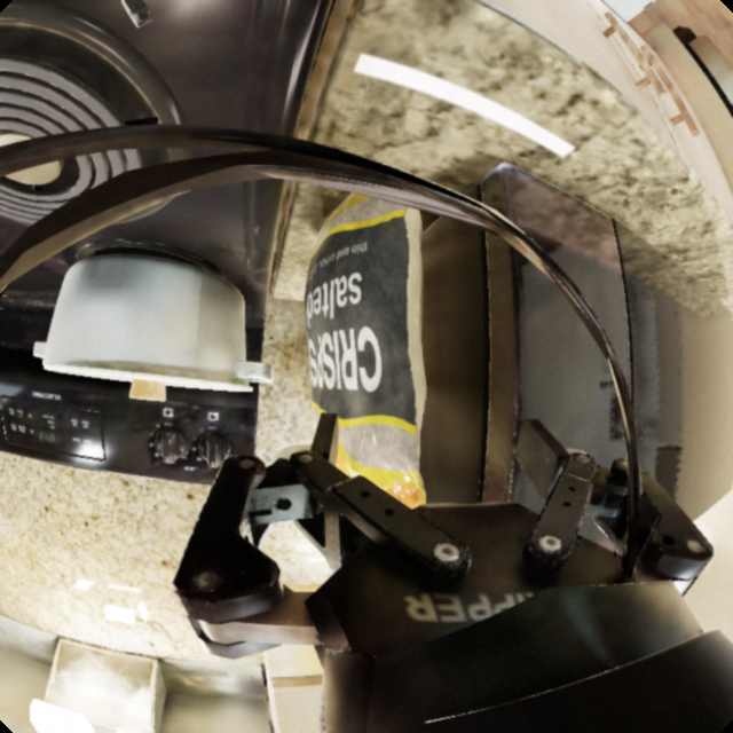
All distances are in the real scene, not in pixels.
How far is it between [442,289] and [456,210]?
0.26 m

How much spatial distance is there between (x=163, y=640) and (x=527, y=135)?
100.1 centimetres

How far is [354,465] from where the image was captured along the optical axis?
9.67 inches

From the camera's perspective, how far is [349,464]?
254mm

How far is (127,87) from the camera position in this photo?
114 millimetres

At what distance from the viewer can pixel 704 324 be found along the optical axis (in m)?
0.32

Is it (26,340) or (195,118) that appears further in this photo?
(26,340)

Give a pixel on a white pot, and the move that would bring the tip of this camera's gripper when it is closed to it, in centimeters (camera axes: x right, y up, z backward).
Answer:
(166, 297), offset (-20.3, 8.8, -9.8)

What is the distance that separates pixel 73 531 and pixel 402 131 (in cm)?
84.9

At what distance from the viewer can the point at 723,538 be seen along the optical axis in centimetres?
37.4

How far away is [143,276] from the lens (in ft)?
0.84

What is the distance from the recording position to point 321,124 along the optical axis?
210 millimetres

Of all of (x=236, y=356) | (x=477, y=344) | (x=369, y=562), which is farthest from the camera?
(x=236, y=356)

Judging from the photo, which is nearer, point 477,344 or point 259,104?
point 259,104

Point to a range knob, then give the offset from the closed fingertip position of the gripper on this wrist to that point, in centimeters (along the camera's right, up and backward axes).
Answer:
(170, 451), offset (-32.4, -10.0, -29.1)

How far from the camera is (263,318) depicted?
53.5cm

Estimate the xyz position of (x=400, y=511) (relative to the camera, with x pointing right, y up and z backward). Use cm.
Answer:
(0.8, -3.5, -8.0)

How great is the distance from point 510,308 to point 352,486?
167 millimetres

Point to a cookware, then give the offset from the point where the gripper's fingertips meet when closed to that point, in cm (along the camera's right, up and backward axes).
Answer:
(141, 381), offset (-27.2, 1.2, -15.5)

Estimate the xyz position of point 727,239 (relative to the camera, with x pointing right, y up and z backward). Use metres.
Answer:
(0.424, 0.148, -0.234)
